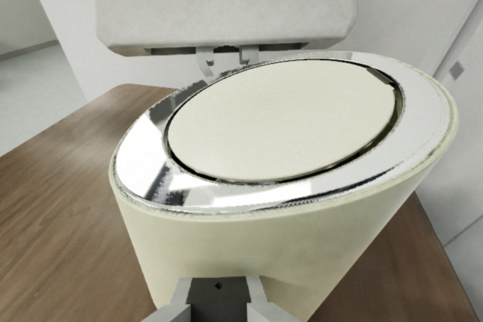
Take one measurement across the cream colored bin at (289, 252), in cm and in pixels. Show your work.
Actual size ≈ 17.9 cm
Edge pixels: (153, 303), (359, 51)
Size in the image = √((359 − 153)² + (303 − 51)²) = 325 px
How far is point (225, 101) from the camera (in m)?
0.117
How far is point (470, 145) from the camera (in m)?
0.289
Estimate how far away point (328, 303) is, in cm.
17.8
